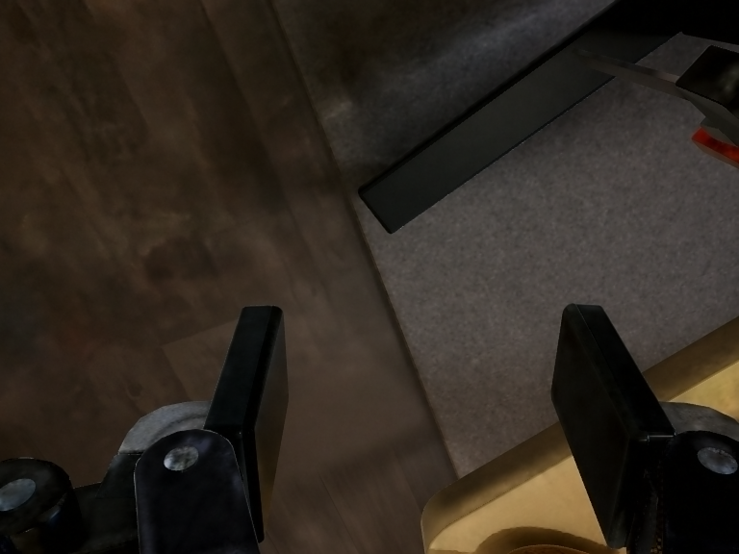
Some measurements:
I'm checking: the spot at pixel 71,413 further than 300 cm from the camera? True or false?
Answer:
false
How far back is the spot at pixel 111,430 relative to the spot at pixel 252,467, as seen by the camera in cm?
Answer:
113.3 cm
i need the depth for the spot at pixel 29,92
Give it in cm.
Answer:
97.2 cm
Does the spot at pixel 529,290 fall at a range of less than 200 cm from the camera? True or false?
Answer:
true
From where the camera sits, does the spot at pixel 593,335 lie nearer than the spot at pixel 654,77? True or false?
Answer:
true
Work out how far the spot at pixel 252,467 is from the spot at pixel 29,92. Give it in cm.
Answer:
104.1 cm
